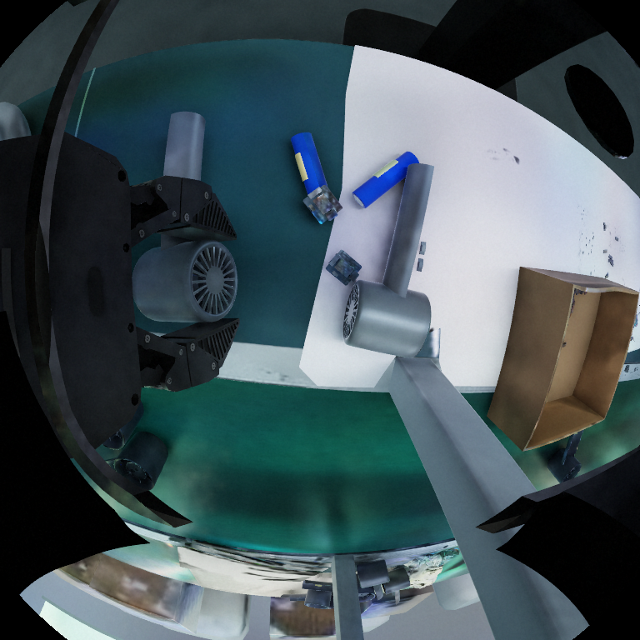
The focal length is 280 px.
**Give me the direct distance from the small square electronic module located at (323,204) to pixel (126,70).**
296 mm

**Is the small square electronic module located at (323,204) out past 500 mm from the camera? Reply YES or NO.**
NO

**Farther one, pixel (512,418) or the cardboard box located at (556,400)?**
the cardboard box located at (556,400)

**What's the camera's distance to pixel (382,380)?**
300 mm

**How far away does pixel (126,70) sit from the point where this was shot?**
172 mm

